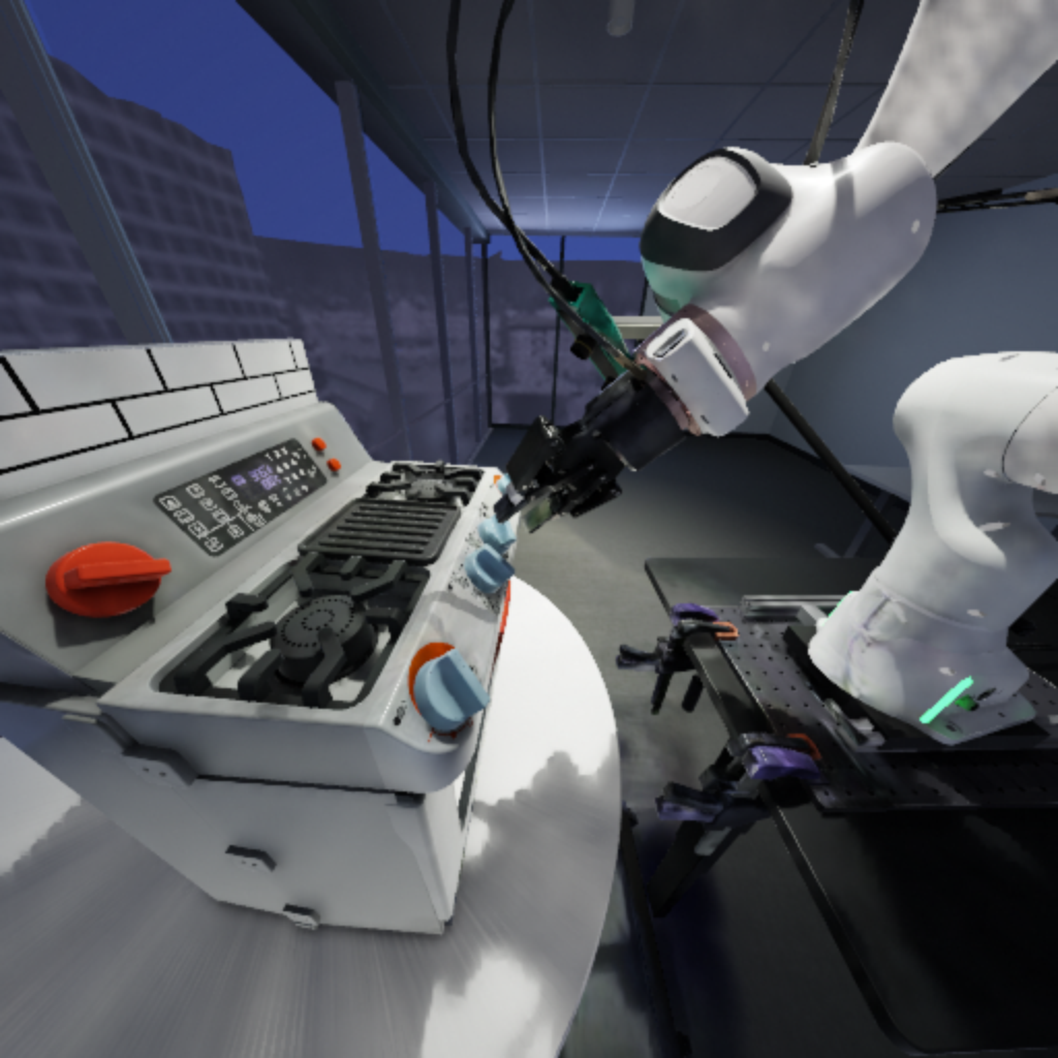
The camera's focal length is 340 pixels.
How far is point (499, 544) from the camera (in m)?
0.35
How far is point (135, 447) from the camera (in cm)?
25.7
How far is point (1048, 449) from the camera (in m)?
0.28
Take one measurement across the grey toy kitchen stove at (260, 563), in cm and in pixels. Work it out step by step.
Actual size: about 55.7 cm
Edges: (260, 338), (260, 908)
Size in the image = 908 - 338 = 570 px
